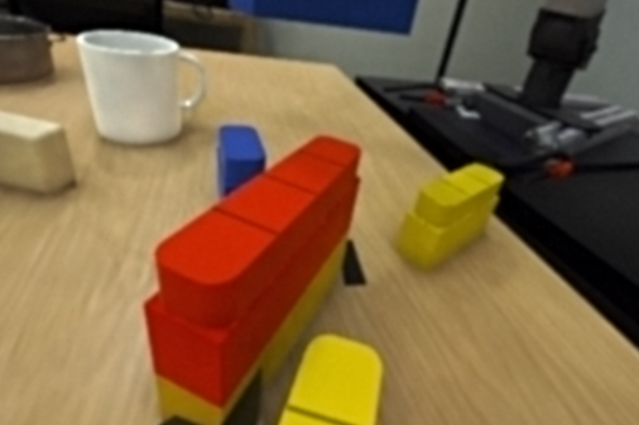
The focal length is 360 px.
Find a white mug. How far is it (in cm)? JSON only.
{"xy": [151, 85], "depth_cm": 32.4}
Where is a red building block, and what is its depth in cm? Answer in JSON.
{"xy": [270, 253], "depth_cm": 12.3}
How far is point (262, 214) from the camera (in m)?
0.133
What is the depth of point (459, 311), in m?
0.239
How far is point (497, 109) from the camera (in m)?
0.569
